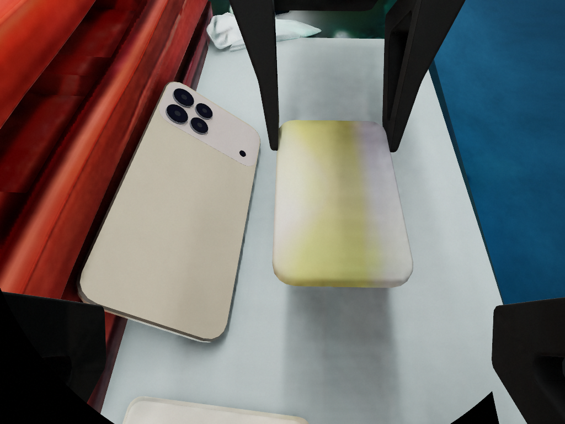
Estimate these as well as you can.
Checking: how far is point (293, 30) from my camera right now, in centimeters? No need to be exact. Close to 41 cm.
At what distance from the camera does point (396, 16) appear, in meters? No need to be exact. Point (396, 16) sits about 0.19 m away.
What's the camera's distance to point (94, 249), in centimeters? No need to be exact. The depth is 19 cm.
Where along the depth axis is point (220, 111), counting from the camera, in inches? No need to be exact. Roughly 11 in from the viewpoint.
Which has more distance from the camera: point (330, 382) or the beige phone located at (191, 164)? The beige phone located at (191, 164).
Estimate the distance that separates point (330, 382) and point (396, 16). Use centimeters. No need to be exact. Approximately 18 cm.
